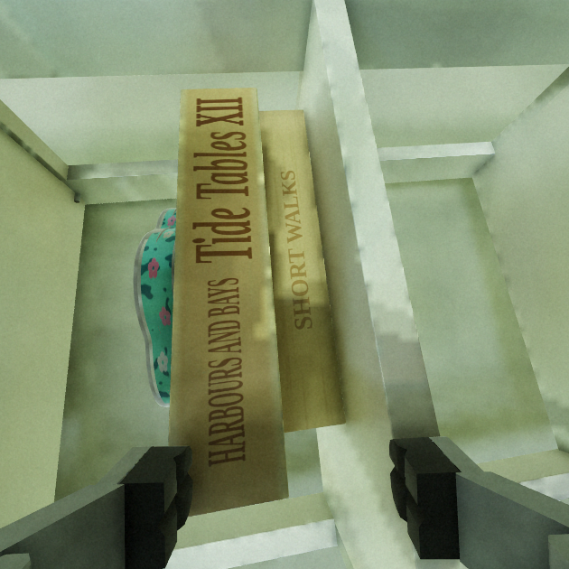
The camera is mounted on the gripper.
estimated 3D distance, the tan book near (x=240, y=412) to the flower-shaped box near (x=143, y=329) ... 5.9 centimetres.
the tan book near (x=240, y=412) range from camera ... 10.6 centimetres.
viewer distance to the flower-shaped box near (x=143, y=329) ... 13.1 centimetres.
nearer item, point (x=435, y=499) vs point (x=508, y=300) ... Point (x=435, y=499).
